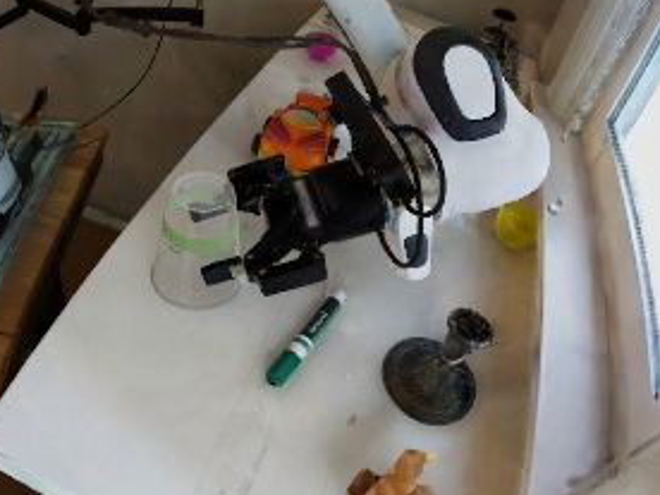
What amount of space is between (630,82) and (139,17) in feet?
2.805

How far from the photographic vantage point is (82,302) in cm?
46.5

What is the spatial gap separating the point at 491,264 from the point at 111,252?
1.403 feet

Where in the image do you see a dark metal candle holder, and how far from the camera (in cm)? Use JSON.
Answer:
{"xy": [414, 393], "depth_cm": 47.3}

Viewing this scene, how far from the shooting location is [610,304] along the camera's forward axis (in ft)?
1.706

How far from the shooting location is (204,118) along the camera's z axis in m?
1.511

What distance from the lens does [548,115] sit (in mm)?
805

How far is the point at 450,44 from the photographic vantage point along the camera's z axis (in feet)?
1.498

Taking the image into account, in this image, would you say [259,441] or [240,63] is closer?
[259,441]

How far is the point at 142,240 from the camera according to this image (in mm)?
533

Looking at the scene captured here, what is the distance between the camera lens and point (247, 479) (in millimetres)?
393

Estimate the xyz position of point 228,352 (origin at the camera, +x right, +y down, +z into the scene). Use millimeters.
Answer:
(-89, 93, 468)

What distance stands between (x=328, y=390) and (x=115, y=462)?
0.193 metres

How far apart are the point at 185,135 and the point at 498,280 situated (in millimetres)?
1196

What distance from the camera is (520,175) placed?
488mm

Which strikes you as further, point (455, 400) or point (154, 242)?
point (154, 242)

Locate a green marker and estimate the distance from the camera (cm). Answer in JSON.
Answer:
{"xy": [335, 300], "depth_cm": 51.6}

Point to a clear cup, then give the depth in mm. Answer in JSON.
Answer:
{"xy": [199, 223], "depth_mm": 431}

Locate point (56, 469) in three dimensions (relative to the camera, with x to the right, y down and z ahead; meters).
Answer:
(-0.210, 0.168, 0.356)

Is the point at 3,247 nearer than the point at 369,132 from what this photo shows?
No
